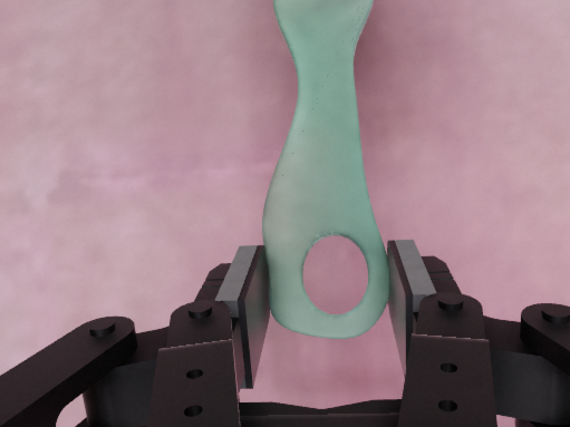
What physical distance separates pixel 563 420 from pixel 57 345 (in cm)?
9.5

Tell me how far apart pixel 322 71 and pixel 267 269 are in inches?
2.34

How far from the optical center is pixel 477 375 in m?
0.08

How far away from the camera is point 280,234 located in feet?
0.51

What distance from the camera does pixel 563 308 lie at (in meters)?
0.10

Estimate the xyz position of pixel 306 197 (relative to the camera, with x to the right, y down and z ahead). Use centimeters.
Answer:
(0.6, -0.4, 15.8)

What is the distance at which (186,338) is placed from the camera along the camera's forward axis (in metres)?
0.11

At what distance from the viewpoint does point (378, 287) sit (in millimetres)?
150

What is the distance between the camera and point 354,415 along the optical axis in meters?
0.08

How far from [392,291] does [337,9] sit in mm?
85

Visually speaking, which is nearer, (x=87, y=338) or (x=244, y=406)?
(x=244, y=406)

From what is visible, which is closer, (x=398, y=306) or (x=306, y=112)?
(x=398, y=306)

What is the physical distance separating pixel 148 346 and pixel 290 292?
4.8 centimetres

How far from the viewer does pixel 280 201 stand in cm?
15.8

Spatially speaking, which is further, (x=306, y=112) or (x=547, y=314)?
(x=306, y=112)

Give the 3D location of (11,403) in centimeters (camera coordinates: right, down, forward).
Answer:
(-4.3, 3.0, 9.1)

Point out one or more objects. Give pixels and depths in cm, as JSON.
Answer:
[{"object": "green utensil", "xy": [326, 21], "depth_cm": 16.8}]

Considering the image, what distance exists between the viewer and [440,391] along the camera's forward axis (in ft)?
0.25
